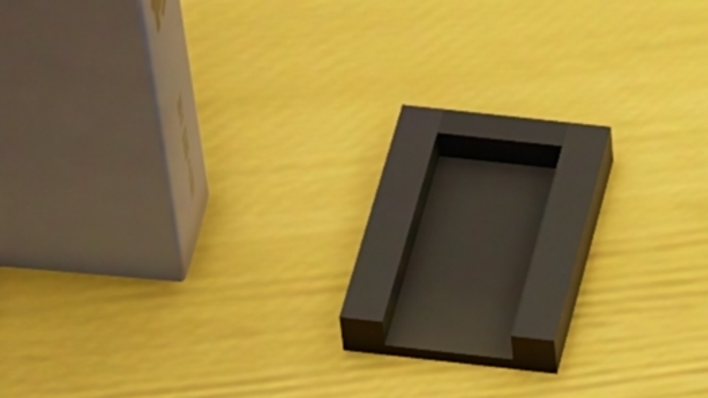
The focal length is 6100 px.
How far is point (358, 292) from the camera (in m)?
1.59
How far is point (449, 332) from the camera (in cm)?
159.0
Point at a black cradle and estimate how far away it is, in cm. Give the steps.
Pixel: (496, 263)
Edge pixels: (371, 210), (585, 266)
Size in the image = sqrt((585 - 371)**2 + (266 - 210)**2) = 221 px
Real size ~ 5.9 cm
Distance = focal length * real size / size in the image = 6100 * 5.9 / 221 = 162.9 cm
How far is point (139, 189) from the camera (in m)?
1.58
